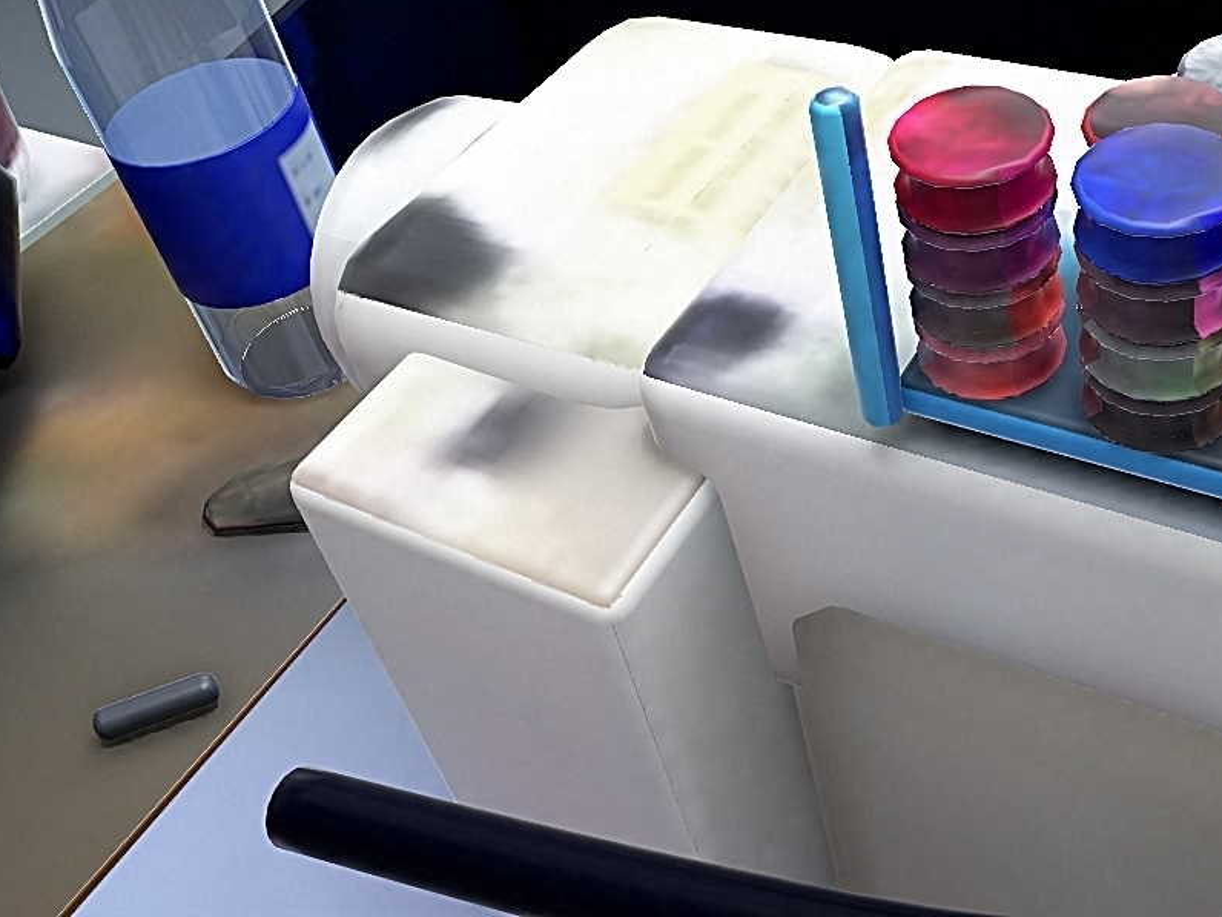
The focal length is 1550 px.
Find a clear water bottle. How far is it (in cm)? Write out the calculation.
Location: (117, 20)
Opposite edges: (103, 146), (286, 55)
Apparent size = √((286 − 103)² + (146 − 55)²) = 204 px
True size ≈ 6.5 cm
Distance from the camera = focal length × true size ÷ apparent size = 1550 × 6.5 ÷ 204 = 49.4 cm
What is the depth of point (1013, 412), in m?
0.197
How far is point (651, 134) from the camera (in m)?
0.281
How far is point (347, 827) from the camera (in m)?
0.203
